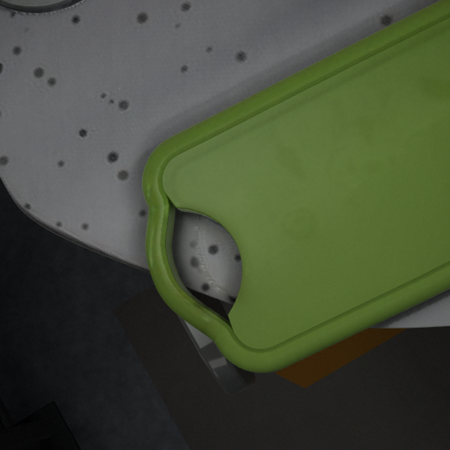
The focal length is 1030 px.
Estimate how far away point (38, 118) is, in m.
0.325
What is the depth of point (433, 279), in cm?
29.6
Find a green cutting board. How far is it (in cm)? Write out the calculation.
Position in the image: (340, 223)
Edge pixels: (295, 72), (412, 307)
Apparent size = √((412 − 295)² + (307 − 72)²) = 263 px
Actual size ≈ 7.7 cm
Depth = focal length × actual size ÷ apparent size = 1030 × 7.7 ÷ 263 = 30.2 cm
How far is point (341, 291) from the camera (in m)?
0.299
